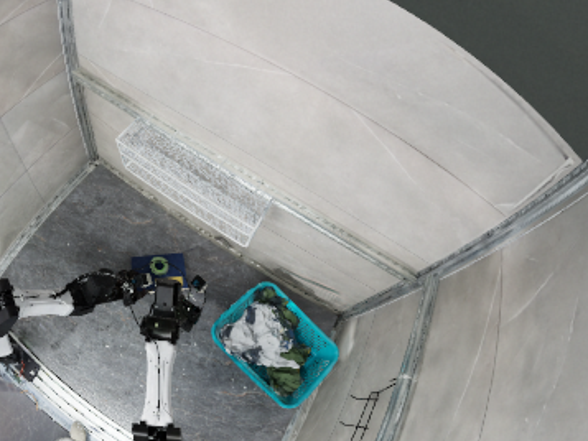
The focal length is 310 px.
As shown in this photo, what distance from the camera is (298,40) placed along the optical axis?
1.450 feet

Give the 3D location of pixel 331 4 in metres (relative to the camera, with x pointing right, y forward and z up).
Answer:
(0.053, 0.375, 0.315)

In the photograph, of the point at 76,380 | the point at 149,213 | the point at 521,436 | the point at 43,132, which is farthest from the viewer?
the point at 149,213

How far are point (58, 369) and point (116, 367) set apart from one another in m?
0.204

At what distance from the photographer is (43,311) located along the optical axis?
548 millimetres

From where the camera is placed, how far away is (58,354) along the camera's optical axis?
72.3 centimetres

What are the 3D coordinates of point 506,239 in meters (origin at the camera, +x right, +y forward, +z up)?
(0.427, 0.525, -0.043)

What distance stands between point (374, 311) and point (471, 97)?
75.5 centimetres

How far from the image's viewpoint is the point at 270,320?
0.924 meters

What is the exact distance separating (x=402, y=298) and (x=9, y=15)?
1312 mm

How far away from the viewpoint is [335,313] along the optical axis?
1.120 m

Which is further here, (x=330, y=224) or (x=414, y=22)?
(x=330, y=224)

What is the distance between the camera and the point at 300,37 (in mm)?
436

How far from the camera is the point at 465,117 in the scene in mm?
419

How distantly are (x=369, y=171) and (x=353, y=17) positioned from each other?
30.2cm

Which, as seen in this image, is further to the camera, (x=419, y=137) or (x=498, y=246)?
(x=498, y=246)

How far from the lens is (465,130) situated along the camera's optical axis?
43.5 centimetres

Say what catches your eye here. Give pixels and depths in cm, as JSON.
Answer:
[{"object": "teal plastic basket", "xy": [295, 400], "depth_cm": 83.1}, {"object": "olive green clothing", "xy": [269, 293], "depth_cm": 96.6}]
